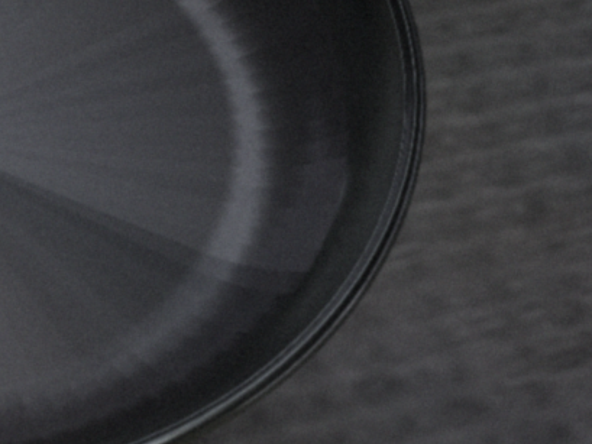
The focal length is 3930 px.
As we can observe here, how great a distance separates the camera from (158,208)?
52.5cm

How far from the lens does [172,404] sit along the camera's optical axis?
0.500 metres

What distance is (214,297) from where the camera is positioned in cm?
51.6

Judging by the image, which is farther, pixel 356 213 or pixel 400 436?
pixel 400 436

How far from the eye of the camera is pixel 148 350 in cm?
51.0

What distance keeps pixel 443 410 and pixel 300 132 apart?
119 millimetres

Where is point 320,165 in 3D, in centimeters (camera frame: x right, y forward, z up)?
(0.3, 52.8, 0.8)

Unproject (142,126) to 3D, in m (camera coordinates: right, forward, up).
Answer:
(-0.021, 0.534, 0.013)

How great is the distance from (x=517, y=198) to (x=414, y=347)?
0.037 m

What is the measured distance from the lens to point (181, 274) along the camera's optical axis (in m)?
0.519

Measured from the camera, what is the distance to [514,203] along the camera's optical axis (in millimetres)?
668

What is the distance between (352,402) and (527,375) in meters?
0.030

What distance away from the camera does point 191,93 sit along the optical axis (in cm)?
53.8

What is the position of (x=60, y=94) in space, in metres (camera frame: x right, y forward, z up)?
(-0.032, 0.536, 0.017)

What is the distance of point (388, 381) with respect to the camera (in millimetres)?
643

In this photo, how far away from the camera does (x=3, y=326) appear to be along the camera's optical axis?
0.512m

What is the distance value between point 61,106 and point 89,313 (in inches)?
1.39

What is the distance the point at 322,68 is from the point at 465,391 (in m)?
0.119

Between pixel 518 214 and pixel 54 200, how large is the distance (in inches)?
6.20
